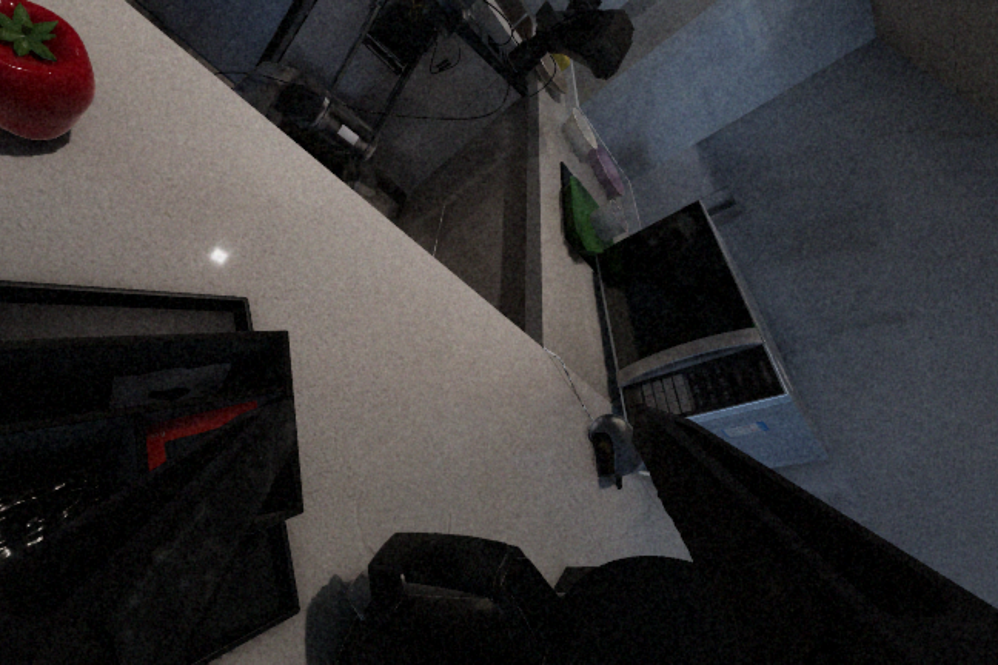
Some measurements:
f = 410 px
Could you estimate how far the point at (x=196, y=113) is from the camera? Tell me briefly.
Approximately 391 mm.
With respect to the gripper, is the point at (x=196, y=113) located on the left or on the right? Tell me briefly.
Left, no doubt.
How much should the hand move up or down, in its own frame, to line up with the point at (x=40, y=90)? Tell me briefly.
Offset is 101 mm up.
Determine if the point at (x=40, y=90) is positioned left of the end effector.
Yes.
